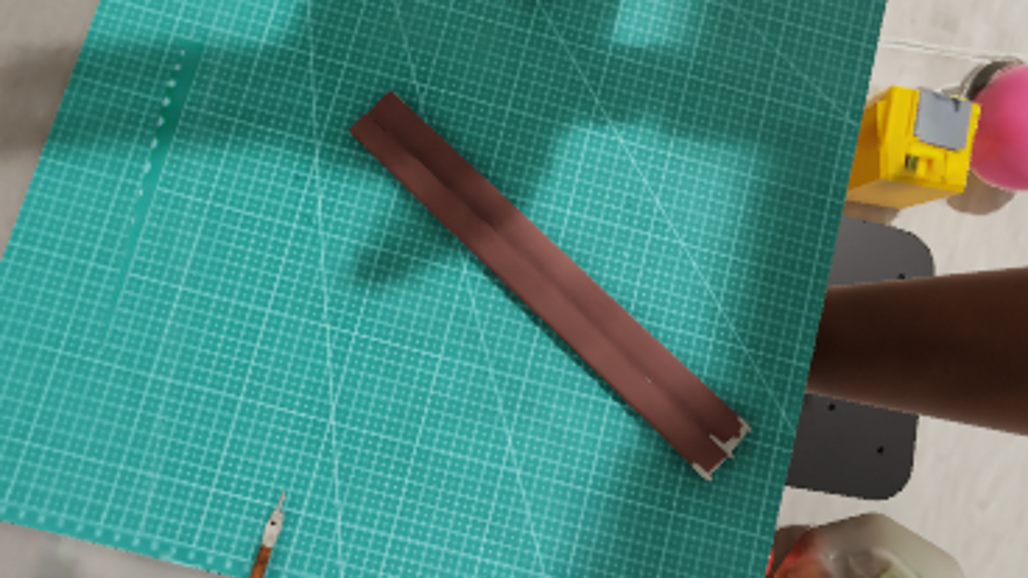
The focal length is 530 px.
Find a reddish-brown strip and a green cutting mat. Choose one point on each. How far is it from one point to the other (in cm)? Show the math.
Reddish-brown strip: pixel (607, 322), depth ≈ 29.4 cm
Green cutting mat: pixel (166, 425), depth ≈ 28.2 cm
Gap across the image ≈ 24.5 cm
Depth gap = 29.4 - 28.2 = 1.2 cm
Distance = √(gap across the image² + depth gap²) = √(24.5² + 1.2²) = 24.5 cm
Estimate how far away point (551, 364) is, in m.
0.30
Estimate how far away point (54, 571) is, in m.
0.28
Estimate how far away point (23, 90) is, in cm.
29.6
